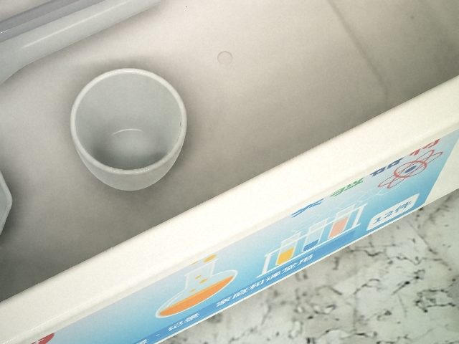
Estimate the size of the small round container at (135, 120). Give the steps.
Physical span: about 4.5 cm
Edges: (86, 84), (170, 168)
Span in pixels = sqrt((170 - 86)^2 + (168 - 84)^2) = 119 px
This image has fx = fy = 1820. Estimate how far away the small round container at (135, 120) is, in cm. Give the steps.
Depth = focal length * physical span / span in pixels = 1820 * 4.5 / 119 = 68.8 cm
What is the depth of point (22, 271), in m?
0.70
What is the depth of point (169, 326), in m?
0.67
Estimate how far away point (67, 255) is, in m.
0.70
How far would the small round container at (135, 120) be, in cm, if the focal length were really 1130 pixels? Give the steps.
Depth = focal length * physical span / span in pixels = 1130 * 4.5 / 119 = 42.7 cm
